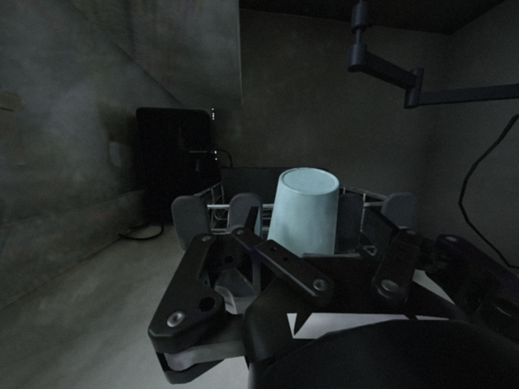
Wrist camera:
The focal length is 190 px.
In which lateral direction, left or right, does the dish rack seen at (184, 222) sit relative to the gripper? Tell me briefly.
My answer: left.

I need to center on pixel (358, 69). Shift left or right? Tell me briefly.
Right, as far as I can tell.

Say whether the arm needs to shift left or right to align with pixel (108, 264). Tell me briefly.
Left, that's it.

How much do the fingers need to go left or right to get in line with pixel (225, 284) (inches)? Tell me briefly.
3.9 in to the left, approximately.

how far up or down should you move the gripper, in its own frame, to line up on the dish rack seen at (184, 222) (inches)? Tell me briefly.
1.2 in down relative to the gripper axis.

